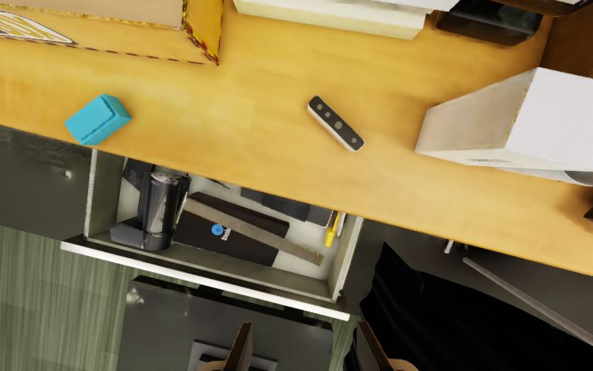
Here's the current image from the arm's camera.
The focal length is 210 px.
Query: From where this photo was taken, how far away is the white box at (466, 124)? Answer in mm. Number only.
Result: 185
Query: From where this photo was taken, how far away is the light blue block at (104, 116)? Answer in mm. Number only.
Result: 246
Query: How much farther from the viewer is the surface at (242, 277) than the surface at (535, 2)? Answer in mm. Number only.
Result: 223
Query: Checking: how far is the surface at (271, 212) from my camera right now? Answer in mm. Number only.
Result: 445
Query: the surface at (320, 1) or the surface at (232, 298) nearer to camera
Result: surface at (320, 1)
